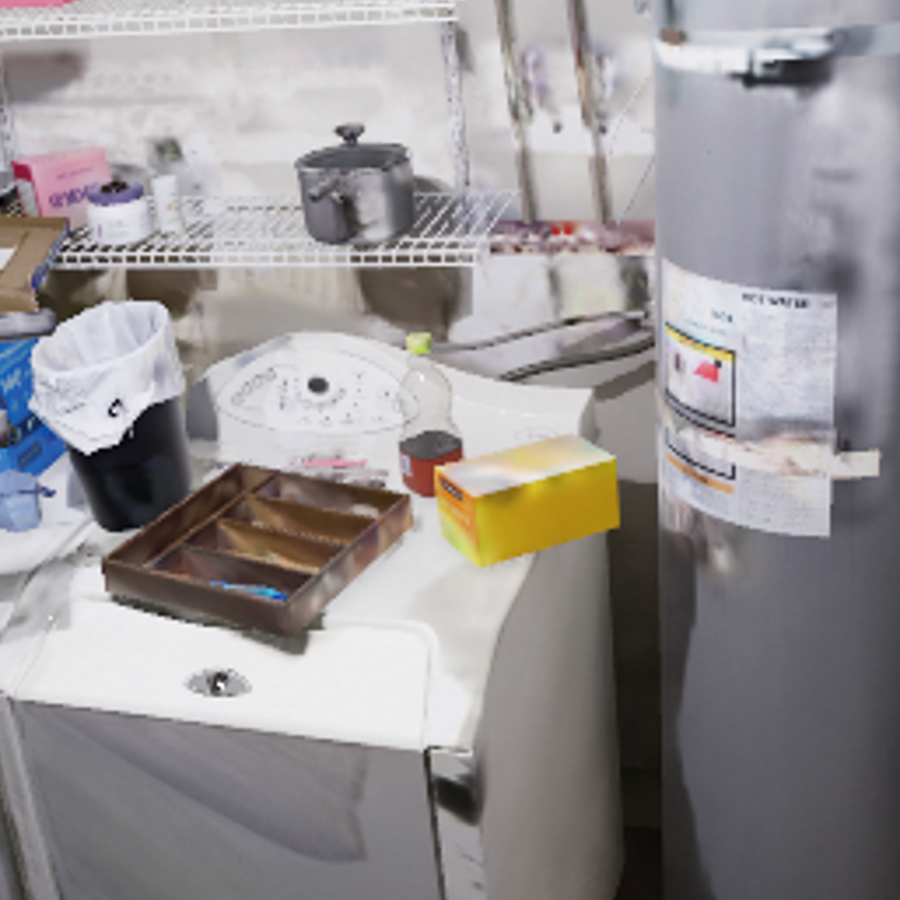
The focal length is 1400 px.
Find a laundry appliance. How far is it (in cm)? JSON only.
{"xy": [302, 852], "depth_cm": 178.0}
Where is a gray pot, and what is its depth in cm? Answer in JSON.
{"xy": [337, 222], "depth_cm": 216.8}
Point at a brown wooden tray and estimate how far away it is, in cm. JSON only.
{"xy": [274, 516], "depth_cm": 198.4}
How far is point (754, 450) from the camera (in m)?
1.949
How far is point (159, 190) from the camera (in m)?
2.304
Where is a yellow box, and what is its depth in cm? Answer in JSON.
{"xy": [485, 492], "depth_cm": 183.8}
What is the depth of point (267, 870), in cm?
180.8
